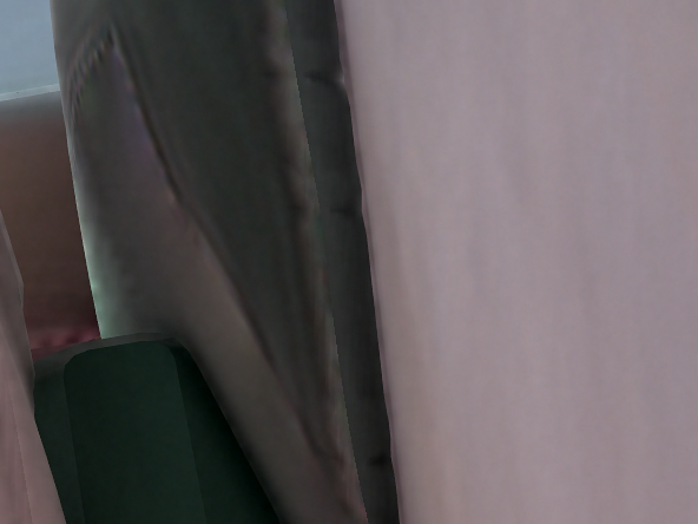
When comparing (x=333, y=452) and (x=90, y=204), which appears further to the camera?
(x=90, y=204)

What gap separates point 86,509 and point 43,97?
45.1cm

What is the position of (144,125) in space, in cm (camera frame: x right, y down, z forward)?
(-4.1, -2.7, 46.2)

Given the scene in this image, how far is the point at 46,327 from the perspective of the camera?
0.997 m

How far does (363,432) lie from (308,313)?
2.4 centimetres

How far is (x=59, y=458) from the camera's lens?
46.6 cm

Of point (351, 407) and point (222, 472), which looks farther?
point (222, 472)

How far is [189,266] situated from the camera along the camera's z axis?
0.464m

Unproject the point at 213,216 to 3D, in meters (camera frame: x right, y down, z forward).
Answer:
(-0.026, -0.009, 0.445)

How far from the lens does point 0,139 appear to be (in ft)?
2.955

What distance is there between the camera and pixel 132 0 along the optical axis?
1.483 ft

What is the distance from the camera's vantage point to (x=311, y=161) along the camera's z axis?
1.358ft

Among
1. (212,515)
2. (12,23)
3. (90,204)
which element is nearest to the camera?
(212,515)

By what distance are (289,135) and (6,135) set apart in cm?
49.8

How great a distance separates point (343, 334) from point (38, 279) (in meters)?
0.568

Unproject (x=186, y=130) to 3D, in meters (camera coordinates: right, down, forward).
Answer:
(-0.031, -0.025, 0.445)

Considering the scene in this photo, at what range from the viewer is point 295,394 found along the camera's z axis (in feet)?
1.412

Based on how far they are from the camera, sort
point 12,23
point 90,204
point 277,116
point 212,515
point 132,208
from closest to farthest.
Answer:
point 277,116 → point 212,515 → point 132,208 → point 90,204 → point 12,23

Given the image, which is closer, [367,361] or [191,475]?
[367,361]

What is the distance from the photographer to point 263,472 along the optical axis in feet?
1.528

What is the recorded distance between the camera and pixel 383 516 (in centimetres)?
42.5

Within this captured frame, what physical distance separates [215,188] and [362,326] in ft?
0.139

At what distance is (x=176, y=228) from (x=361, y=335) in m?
0.059
